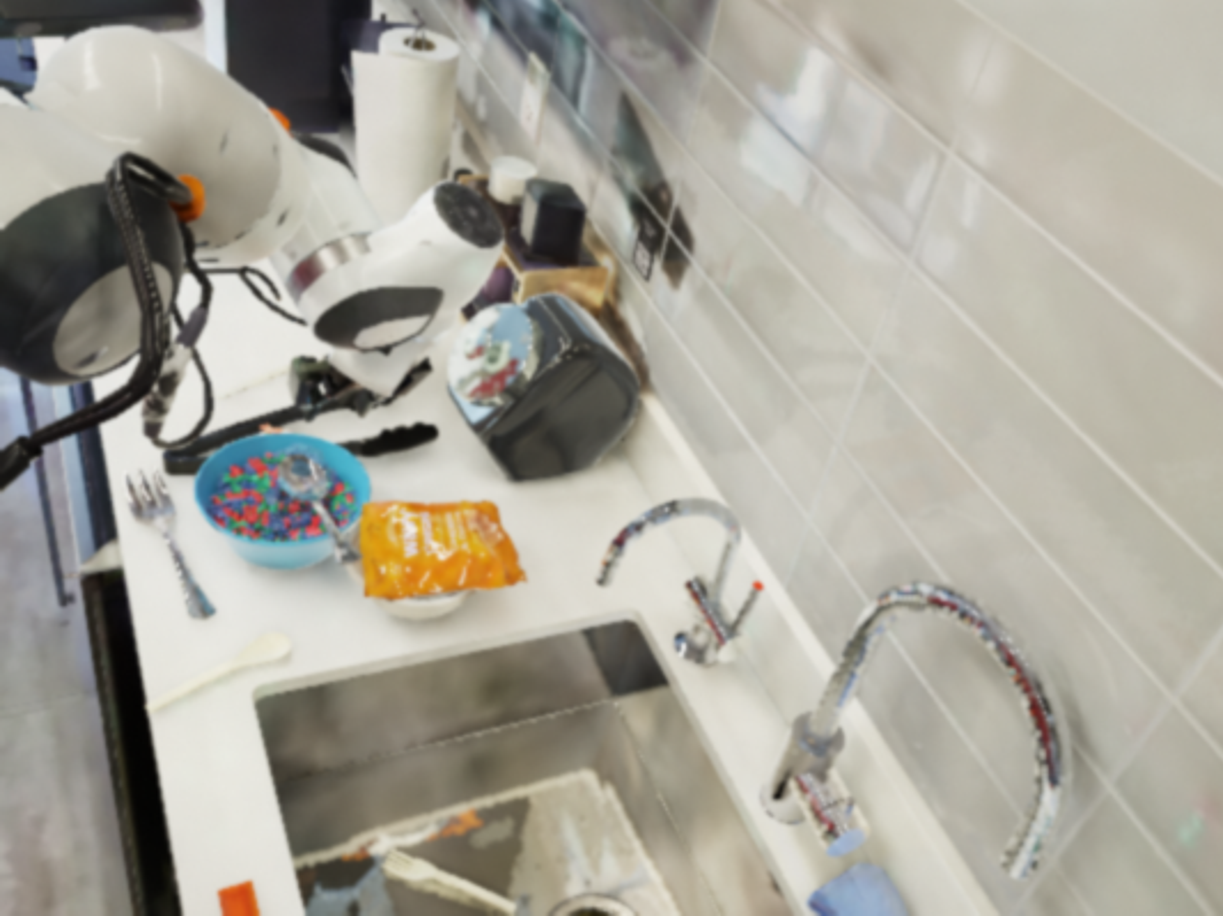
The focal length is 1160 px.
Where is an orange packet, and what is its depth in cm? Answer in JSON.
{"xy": [460, 533], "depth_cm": 120.9}
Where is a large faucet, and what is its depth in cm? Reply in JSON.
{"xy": [804, 767], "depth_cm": 108.7}
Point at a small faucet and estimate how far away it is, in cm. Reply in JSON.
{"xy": [719, 616], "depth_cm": 121.7}
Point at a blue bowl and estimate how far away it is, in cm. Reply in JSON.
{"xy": [203, 492], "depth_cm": 121.7}
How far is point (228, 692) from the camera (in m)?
1.10
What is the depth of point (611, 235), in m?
1.51
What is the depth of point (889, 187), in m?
1.00
